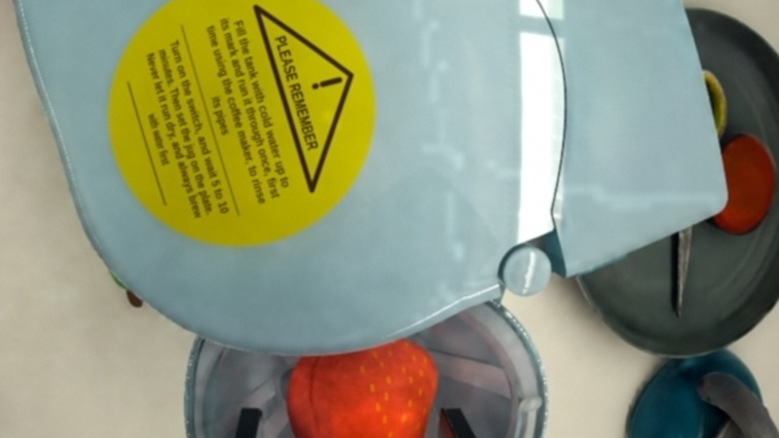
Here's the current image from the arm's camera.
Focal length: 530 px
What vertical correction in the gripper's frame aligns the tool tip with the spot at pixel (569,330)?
0.034 metres down
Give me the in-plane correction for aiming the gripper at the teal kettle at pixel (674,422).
0.257 metres to the right and 0.099 metres down
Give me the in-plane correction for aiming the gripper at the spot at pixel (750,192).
0.309 metres to the right and 0.074 metres up
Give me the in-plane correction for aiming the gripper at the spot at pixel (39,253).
0.212 metres to the left and 0.022 metres up
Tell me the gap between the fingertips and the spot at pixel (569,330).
Approximately 0.246 metres
